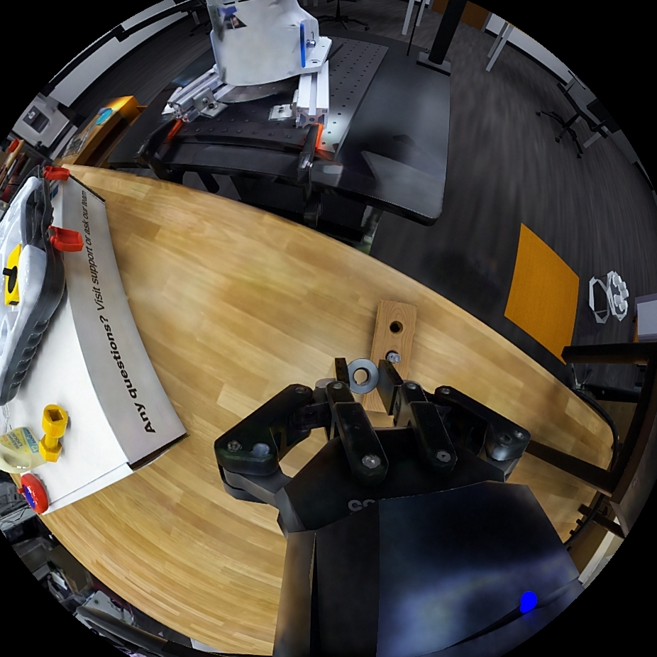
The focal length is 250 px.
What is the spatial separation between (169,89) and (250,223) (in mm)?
467

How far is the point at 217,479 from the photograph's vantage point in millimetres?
252

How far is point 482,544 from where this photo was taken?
0.082ft

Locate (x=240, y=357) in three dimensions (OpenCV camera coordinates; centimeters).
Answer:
(-9.6, 3.1, 26.7)

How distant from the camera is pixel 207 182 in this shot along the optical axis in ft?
1.415

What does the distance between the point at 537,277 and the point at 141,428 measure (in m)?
1.641

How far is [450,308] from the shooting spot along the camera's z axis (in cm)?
27.9

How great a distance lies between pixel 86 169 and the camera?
287mm

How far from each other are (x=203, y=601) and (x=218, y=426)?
0.391 meters

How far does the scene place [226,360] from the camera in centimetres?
26.6

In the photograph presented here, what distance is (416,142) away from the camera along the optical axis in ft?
0.967

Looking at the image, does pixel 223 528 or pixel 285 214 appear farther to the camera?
pixel 285 214

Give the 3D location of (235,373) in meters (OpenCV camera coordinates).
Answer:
(-0.103, 0.049, 0.265)

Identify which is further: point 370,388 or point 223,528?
point 223,528

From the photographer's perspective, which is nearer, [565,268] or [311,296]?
[311,296]

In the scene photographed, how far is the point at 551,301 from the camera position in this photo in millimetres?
1049

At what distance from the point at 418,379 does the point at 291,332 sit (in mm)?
150

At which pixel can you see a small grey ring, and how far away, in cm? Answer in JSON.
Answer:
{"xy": [374, 379], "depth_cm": 16.7}
